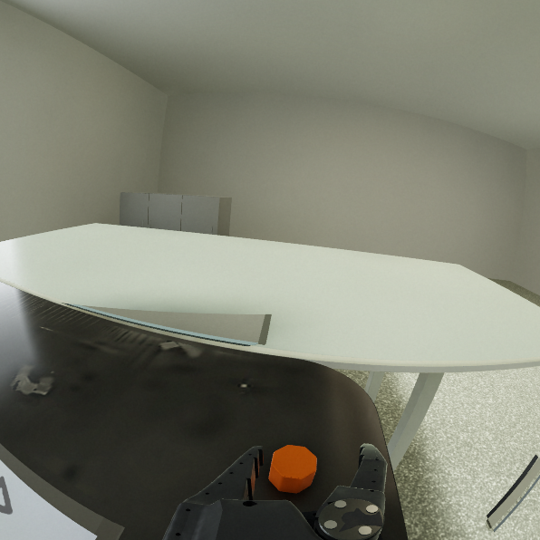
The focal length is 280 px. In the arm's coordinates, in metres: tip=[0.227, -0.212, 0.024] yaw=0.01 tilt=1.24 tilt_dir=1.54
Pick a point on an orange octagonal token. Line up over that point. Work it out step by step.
Orange octagonal token: pixel (296, 467)
Where the gripper would land: (282, 473)
Error right in the picture ≈ 0.009 m
Error up in the picture ≈ 0.006 m
Picture right, in the arm's axes = (cos(yaw), sin(yaw)) = (cos(0.01), sin(0.01)) = (1.000, 0.010)
Picture up, in the arm's axes = (-sin(yaw), cos(yaw)) = (-0.010, 1.000)
Move = error right × picture right + error up × picture up = 0.009 × (1.000, 0.010) + 0.006 × (-0.010, 1.000) = (0.009, 0.006) m
Target = tip + move = (0.227, -0.212) + (0.009, 0.006) = (0.236, -0.206) m
Length of the move = √(0.009² + 0.006²) = 0.011 m
Lined up already (within 0.02 m)? 0.011 < 0.02, so yes
